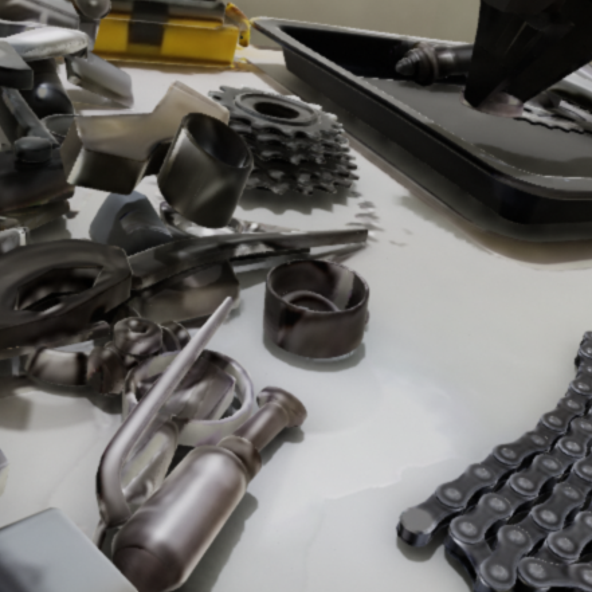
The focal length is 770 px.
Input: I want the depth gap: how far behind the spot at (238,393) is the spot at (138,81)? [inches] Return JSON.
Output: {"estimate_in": 10.1}
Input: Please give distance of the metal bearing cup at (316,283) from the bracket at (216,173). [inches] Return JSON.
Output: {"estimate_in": 2.0}
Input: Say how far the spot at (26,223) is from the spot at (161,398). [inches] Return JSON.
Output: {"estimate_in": 5.0}
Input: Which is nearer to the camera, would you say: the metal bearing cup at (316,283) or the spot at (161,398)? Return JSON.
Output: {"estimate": "spot at (161,398)"}
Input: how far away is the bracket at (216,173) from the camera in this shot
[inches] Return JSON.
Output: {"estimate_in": 9.2}
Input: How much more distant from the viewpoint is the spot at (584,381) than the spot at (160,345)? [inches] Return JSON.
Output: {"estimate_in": 1.2}
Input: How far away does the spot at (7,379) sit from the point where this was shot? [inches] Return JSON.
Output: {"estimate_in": 8.2}
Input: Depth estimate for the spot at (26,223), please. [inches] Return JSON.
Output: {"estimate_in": 10.7}
